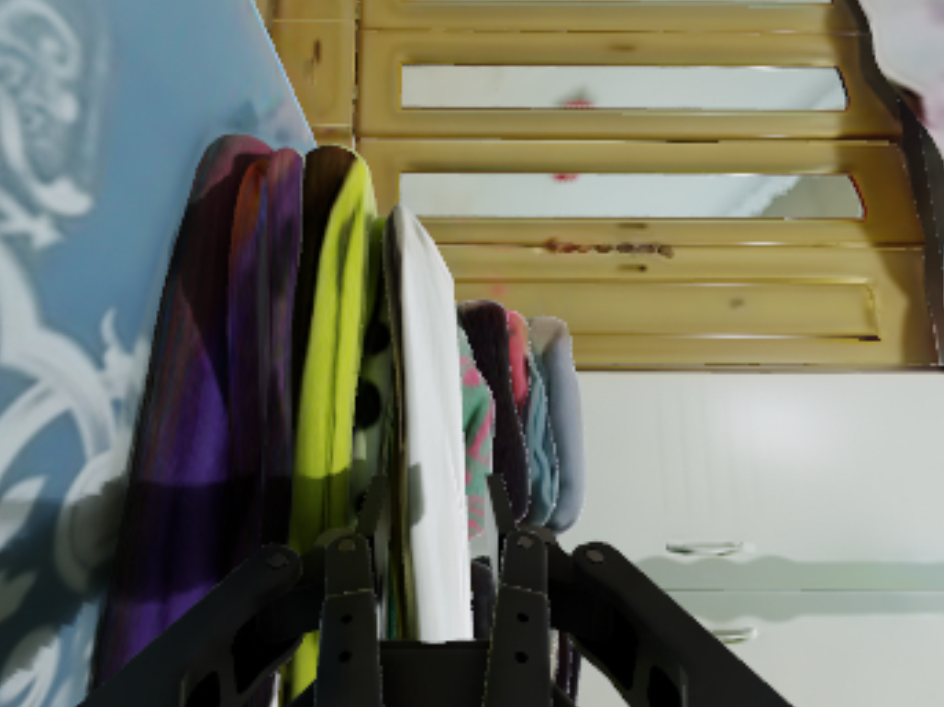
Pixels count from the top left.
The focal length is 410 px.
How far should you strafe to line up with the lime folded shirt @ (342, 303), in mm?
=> 41mm left
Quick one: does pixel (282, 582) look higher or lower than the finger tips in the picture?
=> lower
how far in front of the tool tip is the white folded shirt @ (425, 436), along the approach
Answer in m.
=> 0.024m
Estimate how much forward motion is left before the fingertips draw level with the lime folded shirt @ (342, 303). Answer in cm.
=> 2.4cm
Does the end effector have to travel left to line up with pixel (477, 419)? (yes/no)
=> no
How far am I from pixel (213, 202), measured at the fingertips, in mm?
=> 163mm
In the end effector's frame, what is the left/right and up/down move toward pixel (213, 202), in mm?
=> 103mm left / 119mm up
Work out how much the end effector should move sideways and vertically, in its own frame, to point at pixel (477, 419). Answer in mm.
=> 49mm right / 123mm down
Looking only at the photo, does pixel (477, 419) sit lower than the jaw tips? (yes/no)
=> no
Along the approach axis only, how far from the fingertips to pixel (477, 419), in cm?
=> 37.5cm
